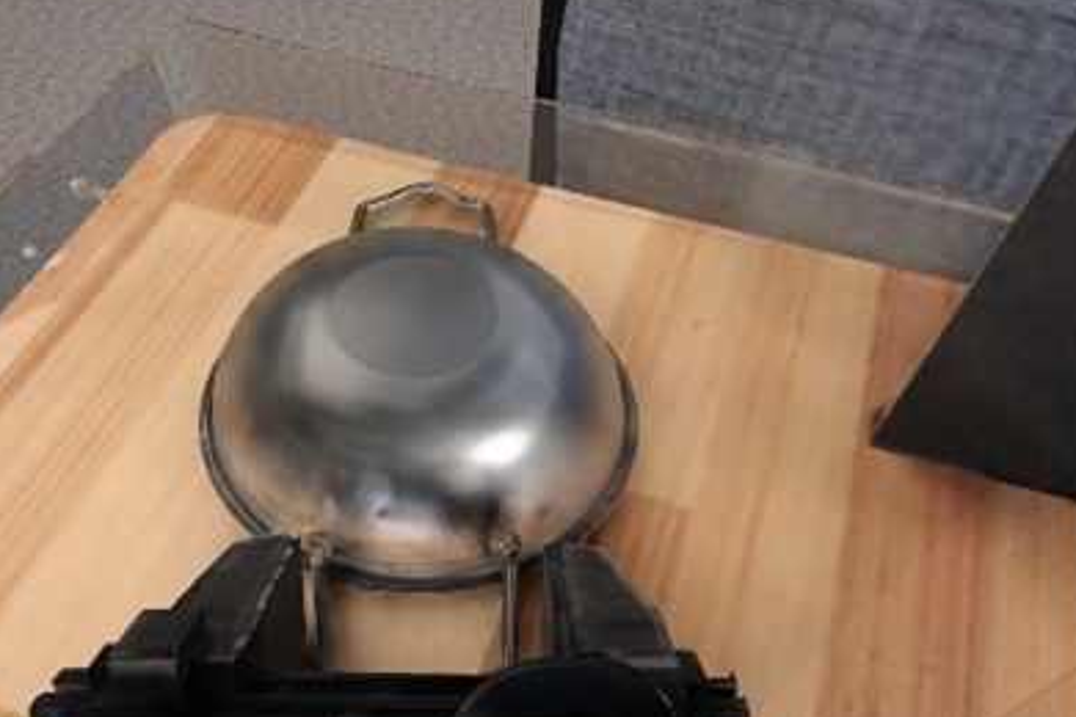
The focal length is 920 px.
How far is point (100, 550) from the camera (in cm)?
18.7
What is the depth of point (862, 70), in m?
0.222
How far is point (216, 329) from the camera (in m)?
0.222
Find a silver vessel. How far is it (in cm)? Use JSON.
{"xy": [395, 406], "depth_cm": 17.2}
